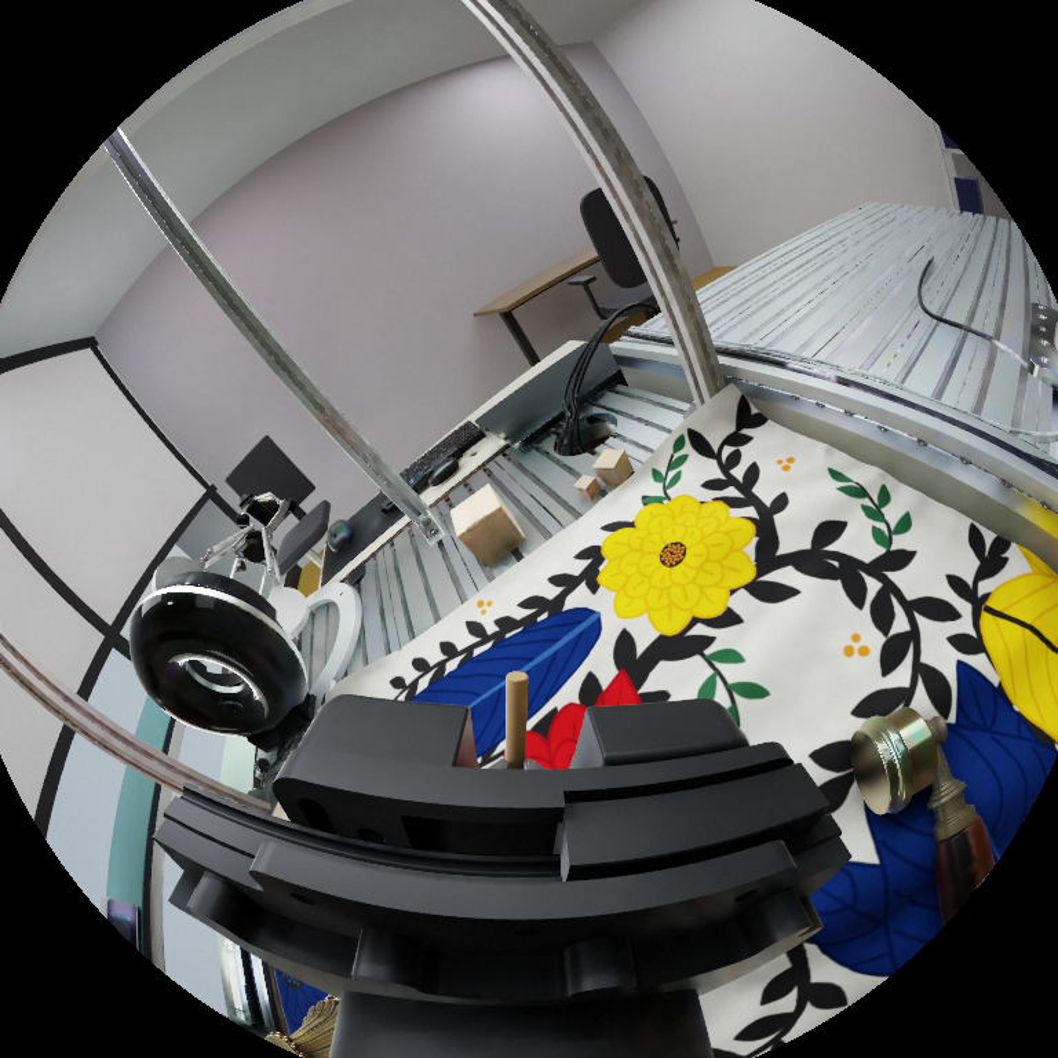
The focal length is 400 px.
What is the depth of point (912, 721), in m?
0.12
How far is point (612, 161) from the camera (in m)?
0.23
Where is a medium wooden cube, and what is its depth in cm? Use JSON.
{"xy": [609, 462], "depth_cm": 42.5}
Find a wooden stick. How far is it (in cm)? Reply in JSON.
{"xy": [515, 683], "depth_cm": 12.7}
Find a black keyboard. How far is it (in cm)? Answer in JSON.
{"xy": [466, 441], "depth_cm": 71.3}
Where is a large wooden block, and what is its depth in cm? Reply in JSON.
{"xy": [470, 522], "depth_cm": 43.0}
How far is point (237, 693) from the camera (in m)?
0.39
